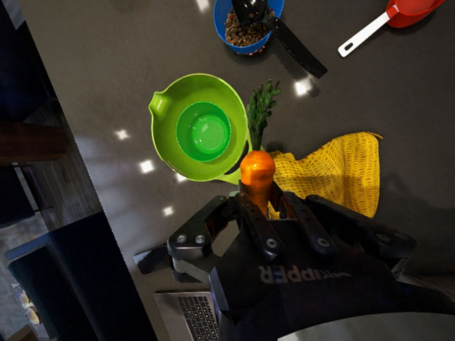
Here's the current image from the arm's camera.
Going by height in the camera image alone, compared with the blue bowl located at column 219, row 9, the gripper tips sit lower.
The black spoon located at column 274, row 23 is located 27 centimeters from the end effector's fingertips.
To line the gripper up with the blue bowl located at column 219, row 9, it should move 5 centimeters to the left and 28 centimeters up.
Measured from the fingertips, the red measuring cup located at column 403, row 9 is 37 centimeters away.
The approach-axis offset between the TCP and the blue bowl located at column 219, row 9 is 18 centimeters.
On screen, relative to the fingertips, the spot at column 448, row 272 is lower.
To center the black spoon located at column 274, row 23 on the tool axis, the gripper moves 4 centimeters to the right and 23 centimeters up.
